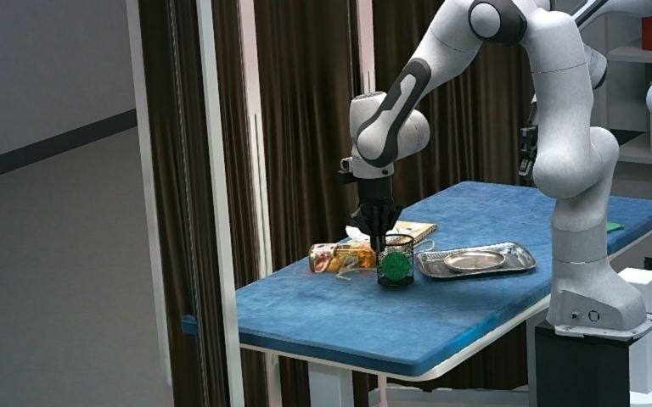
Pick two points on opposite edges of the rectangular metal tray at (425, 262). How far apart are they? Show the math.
Real size ≈ 25.9 cm
Opposite edges: (418, 268), (532, 255)
Apparent size = √((532 − 418)² + (268 − 255)²) = 115 px
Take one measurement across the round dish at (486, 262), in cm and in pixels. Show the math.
Real size ≈ 13.9 cm
Opposite edges: (444, 261), (504, 261)
Apparent size = 504 − 444 = 60 px
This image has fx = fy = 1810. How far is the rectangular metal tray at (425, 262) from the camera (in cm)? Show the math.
Depth = focal length × real size ÷ apparent size = 1810 × 25.9 ÷ 115 = 407.6 cm
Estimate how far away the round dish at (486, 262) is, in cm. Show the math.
Depth = focal length × real size ÷ apparent size = 1810 × 13.9 ÷ 60 = 419.3 cm
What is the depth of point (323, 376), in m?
3.79
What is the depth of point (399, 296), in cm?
391.2
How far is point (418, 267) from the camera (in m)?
4.10
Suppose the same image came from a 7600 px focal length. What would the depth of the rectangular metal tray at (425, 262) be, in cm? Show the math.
Depth = focal length × real size ÷ apparent size = 7600 × 25.9 ÷ 115 = 1711.7 cm
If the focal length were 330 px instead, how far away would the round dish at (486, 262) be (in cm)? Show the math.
Depth = focal length × real size ÷ apparent size = 330 × 13.9 ÷ 60 = 76.5 cm
